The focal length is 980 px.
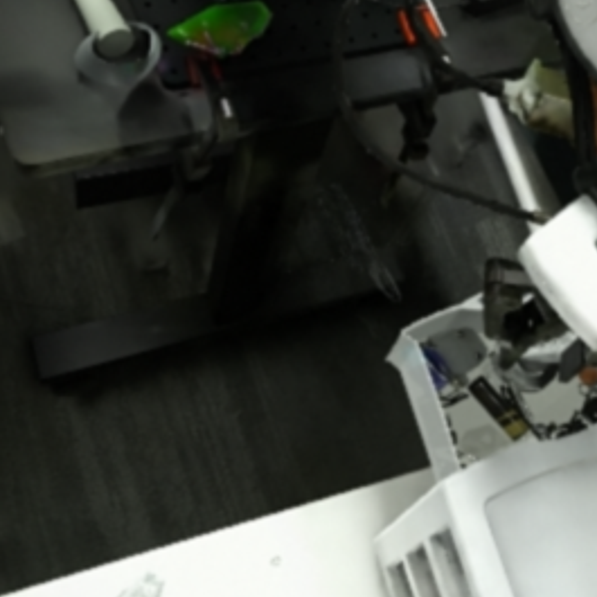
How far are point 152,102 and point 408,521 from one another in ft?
1.566

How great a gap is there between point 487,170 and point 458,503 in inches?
56.76

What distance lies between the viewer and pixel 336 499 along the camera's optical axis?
28.93 inches

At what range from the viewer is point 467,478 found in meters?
0.573

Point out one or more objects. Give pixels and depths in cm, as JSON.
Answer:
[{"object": "controller", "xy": [93, 66], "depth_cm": 89.9}]

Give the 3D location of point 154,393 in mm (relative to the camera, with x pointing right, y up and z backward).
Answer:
(-233, -155, -1628)

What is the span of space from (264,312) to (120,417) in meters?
0.286

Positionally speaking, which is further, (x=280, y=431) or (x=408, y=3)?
(x=280, y=431)

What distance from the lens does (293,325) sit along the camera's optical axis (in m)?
1.719

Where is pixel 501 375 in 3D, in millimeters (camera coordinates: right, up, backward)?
(137, -52, -654)

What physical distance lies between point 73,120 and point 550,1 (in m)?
0.550

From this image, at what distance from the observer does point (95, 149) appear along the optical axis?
0.893 m

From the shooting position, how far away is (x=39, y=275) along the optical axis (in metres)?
1.682

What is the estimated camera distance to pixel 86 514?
1530 mm

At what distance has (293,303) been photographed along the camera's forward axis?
5.315 ft

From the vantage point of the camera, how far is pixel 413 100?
1.018 meters
